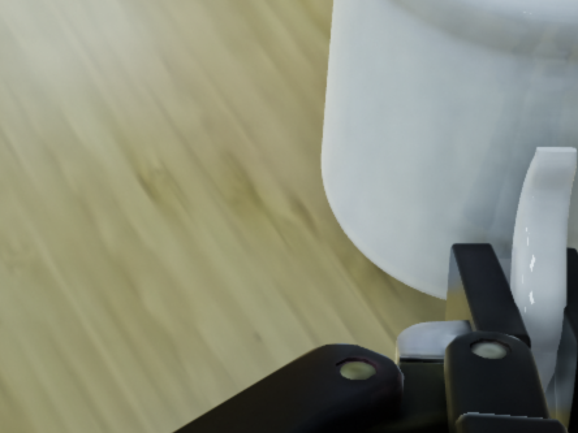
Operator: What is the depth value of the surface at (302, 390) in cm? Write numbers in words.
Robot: Twelve centimetres
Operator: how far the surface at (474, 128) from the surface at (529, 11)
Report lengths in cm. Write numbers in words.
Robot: Three centimetres
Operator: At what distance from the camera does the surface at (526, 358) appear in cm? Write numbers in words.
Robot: Twelve centimetres
